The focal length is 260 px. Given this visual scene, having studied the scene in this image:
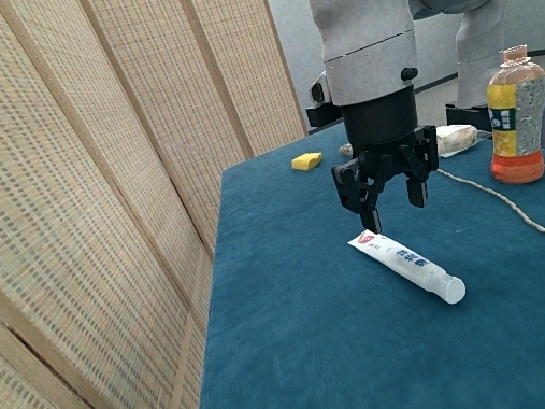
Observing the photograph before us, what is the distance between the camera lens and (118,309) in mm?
637

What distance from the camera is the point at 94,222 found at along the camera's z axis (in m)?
0.653

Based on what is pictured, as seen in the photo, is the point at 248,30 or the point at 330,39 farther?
the point at 248,30

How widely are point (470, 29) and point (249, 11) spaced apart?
1.143 meters

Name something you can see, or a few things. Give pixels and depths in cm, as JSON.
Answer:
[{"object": "white toothpaste tube", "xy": [395, 261], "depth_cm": 37.2}, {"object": "plastic drink bottle", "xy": [512, 130], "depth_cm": 41.7}, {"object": "yellow block", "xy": [302, 159], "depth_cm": 86.5}]

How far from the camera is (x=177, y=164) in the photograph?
133.9 centimetres

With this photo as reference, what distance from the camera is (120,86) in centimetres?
109.6

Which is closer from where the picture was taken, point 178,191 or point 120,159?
point 120,159

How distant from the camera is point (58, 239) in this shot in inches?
20.84

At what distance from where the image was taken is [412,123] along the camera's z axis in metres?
0.261

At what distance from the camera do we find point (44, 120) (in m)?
0.597

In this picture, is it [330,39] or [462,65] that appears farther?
[462,65]

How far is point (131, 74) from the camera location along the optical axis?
1.128m

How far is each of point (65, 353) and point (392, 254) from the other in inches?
23.05

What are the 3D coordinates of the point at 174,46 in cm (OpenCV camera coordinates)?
(-48.9, -78.8, 120.9)

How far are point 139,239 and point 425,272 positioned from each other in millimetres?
809

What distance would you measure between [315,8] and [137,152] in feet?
3.373

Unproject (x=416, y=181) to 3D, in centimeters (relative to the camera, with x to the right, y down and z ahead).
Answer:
(18.6, -3.2, 33.4)
